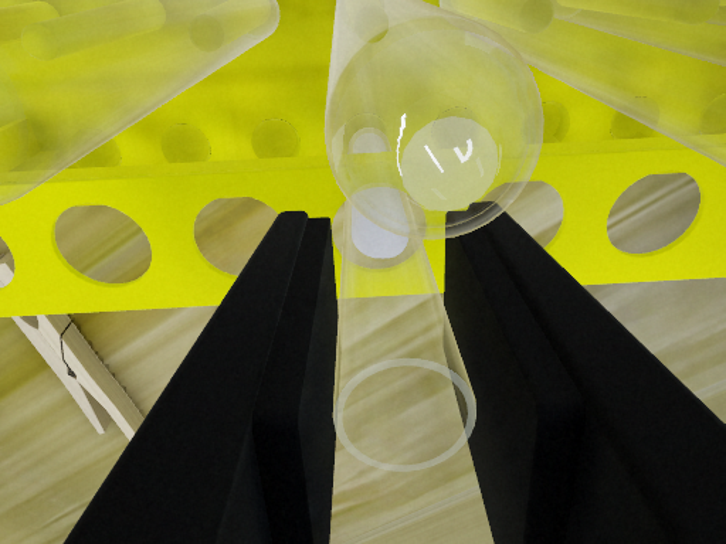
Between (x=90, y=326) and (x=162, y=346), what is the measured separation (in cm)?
3.3

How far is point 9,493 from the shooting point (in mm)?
299

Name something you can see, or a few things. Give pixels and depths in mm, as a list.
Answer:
- empty test tube (477,135): 29 mm
- wooden test tube holder (68,353): 231 mm

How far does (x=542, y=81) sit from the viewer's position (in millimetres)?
172

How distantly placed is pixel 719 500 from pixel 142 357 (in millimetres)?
258

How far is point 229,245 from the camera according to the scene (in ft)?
0.717

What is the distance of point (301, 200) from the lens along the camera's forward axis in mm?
113

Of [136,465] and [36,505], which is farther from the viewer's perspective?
[36,505]

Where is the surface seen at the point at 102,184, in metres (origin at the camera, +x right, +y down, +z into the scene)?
(-0.056, -0.019, 0.109)

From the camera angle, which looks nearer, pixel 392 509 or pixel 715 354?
pixel 715 354

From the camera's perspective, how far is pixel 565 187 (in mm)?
113

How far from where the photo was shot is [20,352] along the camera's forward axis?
0.244m

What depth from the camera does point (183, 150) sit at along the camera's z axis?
18.7 centimetres

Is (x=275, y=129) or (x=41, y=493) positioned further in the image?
(x=41, y=493)

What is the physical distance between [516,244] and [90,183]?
0.307ft

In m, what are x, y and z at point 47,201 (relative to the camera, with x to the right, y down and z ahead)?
(-0.068, -0.015, 0.111)

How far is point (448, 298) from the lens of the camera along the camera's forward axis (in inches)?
2.76

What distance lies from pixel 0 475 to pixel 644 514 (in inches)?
14.11
